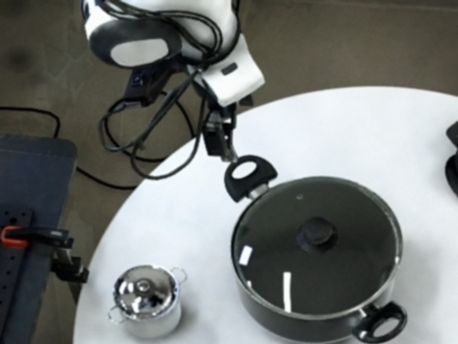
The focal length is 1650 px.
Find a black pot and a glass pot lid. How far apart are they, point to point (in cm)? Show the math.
Black pot: at (293, 330), depth ≈ 242.1 cm
Glass pot lid: at (289, 269), depth ≈ 239.3 cm
Gap in the image plane ≈ 9.0 cm
Depth gap = 242.1 - 239.3 = 2.8 cm
Distance = √(gap in the image plane² + depth gap²) = √(9.0² + 2.8²) = 9.4 cm
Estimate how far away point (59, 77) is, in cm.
363.1
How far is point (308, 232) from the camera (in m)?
2.388
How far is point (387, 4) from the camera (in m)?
3.750
